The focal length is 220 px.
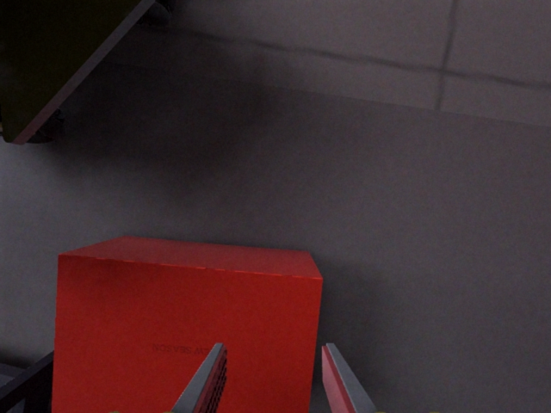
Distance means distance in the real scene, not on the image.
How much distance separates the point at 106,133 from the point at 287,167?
0.296 metres

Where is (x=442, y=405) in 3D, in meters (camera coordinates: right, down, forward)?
(0.287, 0.342, 0.385)

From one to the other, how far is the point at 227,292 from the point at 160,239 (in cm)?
17.6

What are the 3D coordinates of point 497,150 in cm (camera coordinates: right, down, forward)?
(35.6, -9.1, 36.1)

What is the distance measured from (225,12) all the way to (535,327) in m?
0.722

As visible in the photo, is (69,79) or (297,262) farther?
(297,262)

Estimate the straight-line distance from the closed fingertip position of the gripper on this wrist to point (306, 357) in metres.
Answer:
0.148

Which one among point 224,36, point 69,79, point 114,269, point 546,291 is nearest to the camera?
point 69,79

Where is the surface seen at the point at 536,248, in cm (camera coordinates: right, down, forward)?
(43.1, 6.9, 37.0)

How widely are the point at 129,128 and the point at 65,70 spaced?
0.154m

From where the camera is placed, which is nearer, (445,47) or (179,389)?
(179,389)

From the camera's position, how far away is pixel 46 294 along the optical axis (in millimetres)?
374

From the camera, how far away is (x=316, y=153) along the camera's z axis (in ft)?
1.185

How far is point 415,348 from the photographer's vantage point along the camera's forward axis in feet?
1.245

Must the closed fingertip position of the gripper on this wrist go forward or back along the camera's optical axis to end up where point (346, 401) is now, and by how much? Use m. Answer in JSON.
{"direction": "back", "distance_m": 0.047}

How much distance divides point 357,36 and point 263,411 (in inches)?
21.10

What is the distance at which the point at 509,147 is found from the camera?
36.1 centimetres

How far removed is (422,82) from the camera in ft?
1.164

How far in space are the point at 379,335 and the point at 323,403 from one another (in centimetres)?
15.2

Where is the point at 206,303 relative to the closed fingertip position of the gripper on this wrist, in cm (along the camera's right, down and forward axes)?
(-7.9, 1.3, 11.5)

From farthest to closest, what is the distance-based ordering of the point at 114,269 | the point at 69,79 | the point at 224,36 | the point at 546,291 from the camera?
the point at 546,291, the point at 224,36, the point at 114,269, the point at 69,79

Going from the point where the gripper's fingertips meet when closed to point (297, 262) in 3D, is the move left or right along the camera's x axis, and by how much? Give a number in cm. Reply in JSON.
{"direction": "right", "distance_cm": 3.0}

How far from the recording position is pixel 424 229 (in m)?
0.368

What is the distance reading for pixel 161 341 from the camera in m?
0.261

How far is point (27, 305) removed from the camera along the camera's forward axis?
37.6 cm

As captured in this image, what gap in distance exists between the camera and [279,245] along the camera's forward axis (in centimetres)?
37.0
